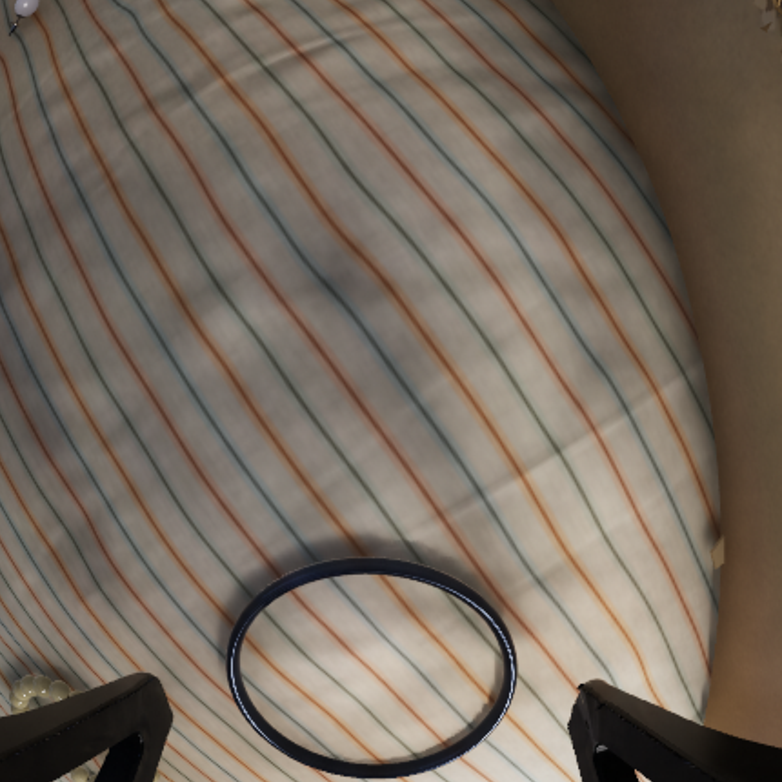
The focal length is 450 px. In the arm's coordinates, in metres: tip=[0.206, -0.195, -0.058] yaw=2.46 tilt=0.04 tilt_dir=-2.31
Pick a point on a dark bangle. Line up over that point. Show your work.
Dark bangle: pixel (501, 637)
Where the gripper would land: (369, 656)
Offset right in the picture ≈ 0.029 m
Offset up in the picture ≈ 0.009 m
Picture right, in the arm's axes = (cos(yaw), sin(yaw)) = (cos(2.46), sin(2.46)) = (-0.777, 0.630)
Picture up, in the arm's axes = (-sin(yaw), cos(yaw)) = (-0.630, -0.777)
Move = offset right × picture right + offset up × picture up = 0.029 × (-0.777, 0.630) + 0.009 × (-0.630, -0.777) = (-0.028, 0.011) m
Goal = tip + move = (0.206, -0.195) + (-0.028, 0.011) = (0.178, -0.184) m
Distance to move = √((-0.028)² + 0.011²) = 0.030 m
Lined up already (within 0.02 m)? 0.030 ≥ 0.02, so no
